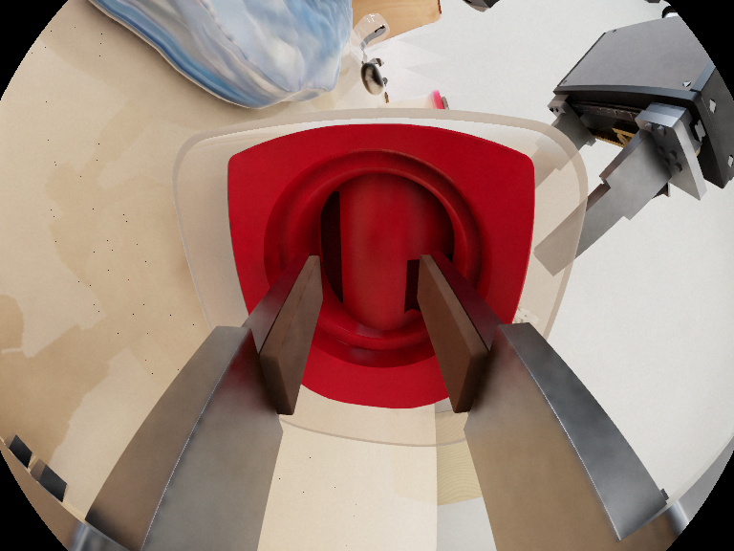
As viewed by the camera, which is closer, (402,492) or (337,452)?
(337,452)

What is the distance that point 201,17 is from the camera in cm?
5.4

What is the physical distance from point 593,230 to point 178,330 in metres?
0.167

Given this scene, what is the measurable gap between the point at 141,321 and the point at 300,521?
135mm

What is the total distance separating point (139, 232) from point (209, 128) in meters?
0.058

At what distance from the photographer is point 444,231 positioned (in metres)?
0.104

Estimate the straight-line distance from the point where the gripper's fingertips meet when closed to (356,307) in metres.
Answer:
0.033

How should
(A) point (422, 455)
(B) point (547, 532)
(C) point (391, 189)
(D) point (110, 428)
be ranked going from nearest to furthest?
1. (B) point (547, 532)
2. (D) point (110, 428)
3. (C) point (391, 189)
4. (A) point (422, 455)

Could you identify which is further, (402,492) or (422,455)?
(422,455)

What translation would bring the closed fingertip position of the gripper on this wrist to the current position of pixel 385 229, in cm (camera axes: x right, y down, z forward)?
(0.6, -1.7, 1.5)

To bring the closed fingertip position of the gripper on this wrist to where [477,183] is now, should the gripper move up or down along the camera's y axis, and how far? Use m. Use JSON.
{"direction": "up", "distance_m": 0.026}

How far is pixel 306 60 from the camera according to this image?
115mm

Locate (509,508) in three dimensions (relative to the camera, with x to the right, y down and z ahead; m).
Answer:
(0.019, 0.031, 0.025)

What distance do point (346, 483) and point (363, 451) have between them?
41mm

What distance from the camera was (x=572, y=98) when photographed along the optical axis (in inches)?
4.98

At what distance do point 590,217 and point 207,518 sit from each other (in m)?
0.142

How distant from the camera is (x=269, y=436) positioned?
1.57 inches

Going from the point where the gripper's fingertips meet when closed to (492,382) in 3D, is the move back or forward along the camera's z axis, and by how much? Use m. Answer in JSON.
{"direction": "back", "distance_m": 0.048}

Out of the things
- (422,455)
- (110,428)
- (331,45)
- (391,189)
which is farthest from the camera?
(422,455)

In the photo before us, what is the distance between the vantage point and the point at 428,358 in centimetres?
9.9

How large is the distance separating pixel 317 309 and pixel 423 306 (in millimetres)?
30

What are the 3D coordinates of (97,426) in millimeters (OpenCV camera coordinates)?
(-72, 40, 42)

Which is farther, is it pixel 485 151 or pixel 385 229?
pixel 385 229

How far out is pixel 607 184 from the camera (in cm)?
8.1

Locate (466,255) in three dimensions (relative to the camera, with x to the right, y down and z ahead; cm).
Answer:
(3.5, -0.7, 9.3)

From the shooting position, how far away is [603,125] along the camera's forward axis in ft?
0.387

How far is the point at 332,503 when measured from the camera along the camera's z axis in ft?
0.475
